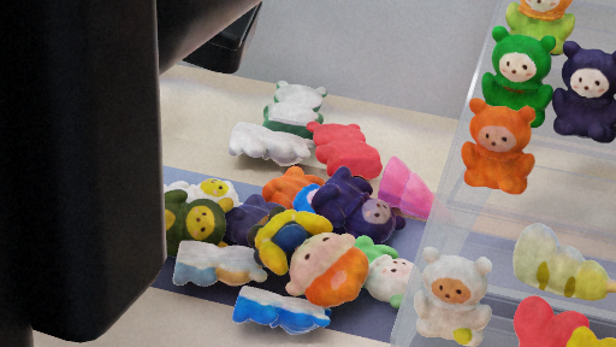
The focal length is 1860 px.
The camera is separated from the orange haired figurine at x=343, y=265 by 41.7in.
The camera is separated from the white bear at x=455, y=277 by 39.7in.
The camera is separated from the bear figurine at x=274, y=315 by 40.8in.
